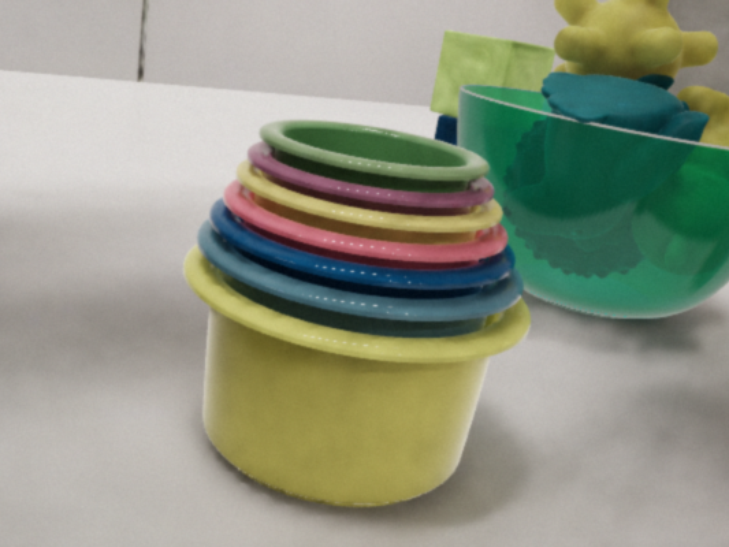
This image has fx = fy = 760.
Please tell me the depth of point (x=32, y=264) as seen from the camera. Use millimetres. Just the number.
282
Guess how far point (x=721, y=48) is from the lens. Use millimetres. Just the number.
1238
Could you check which is nearer to the camera, point (x=364, y=215) or point (x=60, y=346)?
point (x=364, y=215)
